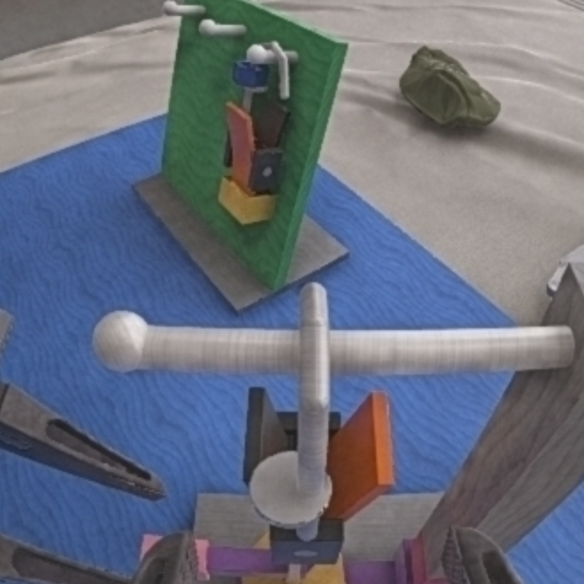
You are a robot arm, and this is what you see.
Operator: Camera-to-olive green cloth at pixel (448, 82) range?
A) 31.8 centimetres
B) 55.2 centimetres
Robot: B)
Operator: Looking at this photo, is the spot at (283, 304) farther from the camera than the orange black gadget at pixel (263, 165)?
A) No
B) Yes
Robot: B)
Operator: The spot at (458, 189) or the spot at (576, 119), farther from camera?
A) the spot at (576, 119)
B) the spot at (458, 189)
Robot: A)
Operator: Would you say the spot at (363, 260) sits under 20 centimetres away from the camera?
A) No
B) Yes
Robot: A)
Operator: Find the real distance, not the image one, between the olive green cloth at pixel (448, 82) and the orange black gadget at pixel (263, 165).
A) 64.5 centimetres
B) 17.1 centimetres
C) 33.2 centimetres
D) 125.3 centimetres
Robot: C)
Operator: Which has more distance from the camera: the spot at (449, 80) or the spot at (400, 350)?
A) the spot at (400, 350)
B) the spot at (449, 80)
Robot: B)
Operator: What distance separates the spot at (54, 254) from the spot at (363, 260)?
A) 39.6 centimetres
B) 9.7 centimetres
C) 24.7 centimetres
D) 15.5 centimetres
Robot: C)
